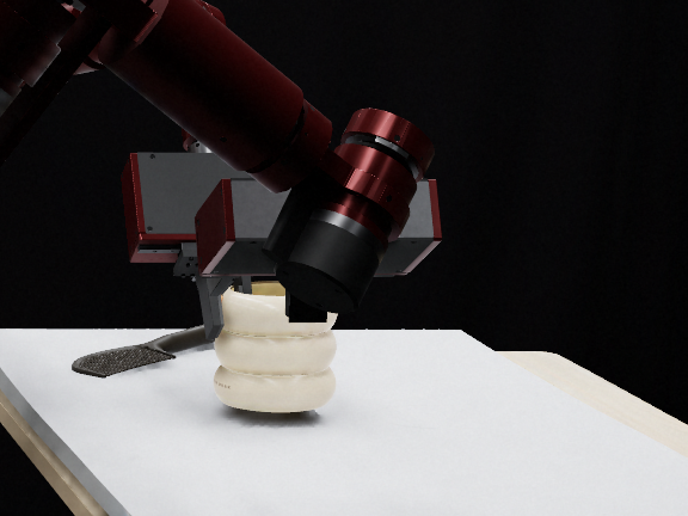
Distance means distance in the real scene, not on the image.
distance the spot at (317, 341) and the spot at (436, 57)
134 cm
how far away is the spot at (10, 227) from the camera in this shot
368 cm
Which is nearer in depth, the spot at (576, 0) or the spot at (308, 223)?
the spot at (308, 223)
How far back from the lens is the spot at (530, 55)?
388 cm
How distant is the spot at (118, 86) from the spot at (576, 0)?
62 cm
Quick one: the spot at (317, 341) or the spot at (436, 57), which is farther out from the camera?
the spot at (436, 57)
